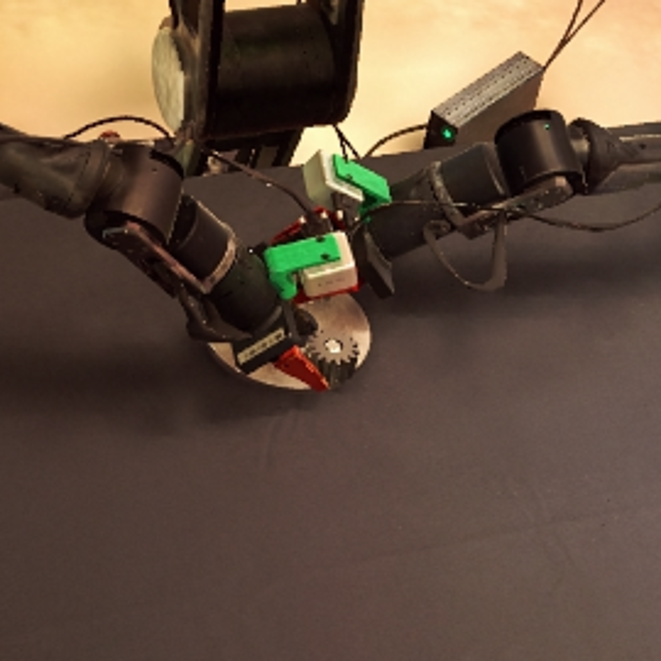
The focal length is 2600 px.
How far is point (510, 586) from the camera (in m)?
1.996
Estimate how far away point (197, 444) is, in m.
2.027
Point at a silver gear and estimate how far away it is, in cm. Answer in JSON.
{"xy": [343, 370], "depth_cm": 208.5}
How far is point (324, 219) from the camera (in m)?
2.038
